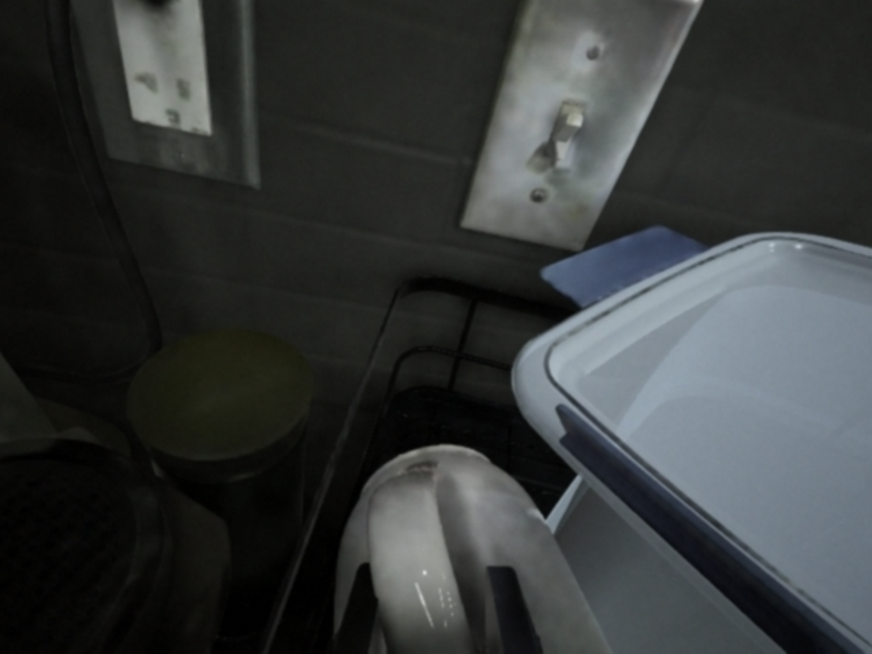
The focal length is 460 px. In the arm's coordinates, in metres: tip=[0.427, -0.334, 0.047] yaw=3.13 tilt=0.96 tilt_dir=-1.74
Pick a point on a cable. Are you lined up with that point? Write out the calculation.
Cable: pixel (74, 114)
Where the gripper would land if lowered straight down: (429, 617)
Offset right in the picture ≈ -0.125 m
Offset up in the picture ≈ 0.109 m
Picture right, in the arm's axes = (cos(yaw), sin(yaw)) = (cos(3.13), sin(3.13)) = (-1.000, 0.012)
Picture up, in the arm's axes = (-sin(yaw), cos(yaw)) = (-0.012, -1.000)
Move = offset right × picture right + offset up × picture up = -0.125 × (-1.000, 0.012) + 0.109 × (-0.012, -1.000) = (0.124, -0.111) m
Target = tip + move = (0.427, -0.334) + (0.124, -0.111) = (0.551, -0.445) m
Distance to move = √(0.124² + (-0.111)²) = 0.166 m
Lined up (within 0.02 m)? 0.166 ≥ 0.02, so no
